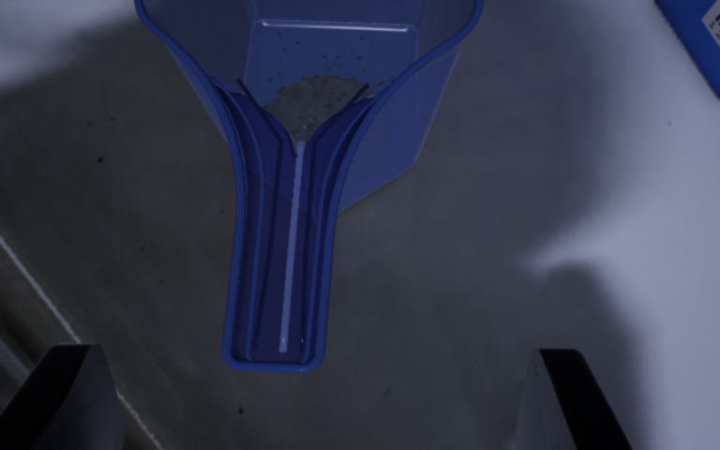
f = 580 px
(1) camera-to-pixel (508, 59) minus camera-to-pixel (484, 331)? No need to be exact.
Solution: 0.03 m
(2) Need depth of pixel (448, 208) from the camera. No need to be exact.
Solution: 0.16 m
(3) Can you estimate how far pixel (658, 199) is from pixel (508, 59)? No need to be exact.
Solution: 0.06 m
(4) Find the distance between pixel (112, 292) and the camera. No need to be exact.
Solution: 0.16 m
